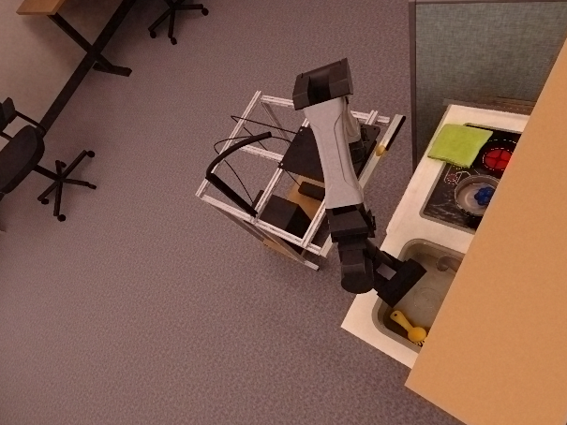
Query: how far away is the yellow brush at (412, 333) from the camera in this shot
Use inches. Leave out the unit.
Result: 29.6
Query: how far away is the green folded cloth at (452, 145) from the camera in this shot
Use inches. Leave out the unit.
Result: 33.0
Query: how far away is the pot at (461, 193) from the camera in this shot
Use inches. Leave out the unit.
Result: 31.4
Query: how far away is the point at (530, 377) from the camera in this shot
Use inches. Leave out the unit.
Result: 11.7
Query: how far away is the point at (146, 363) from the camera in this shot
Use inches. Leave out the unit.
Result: 64.7
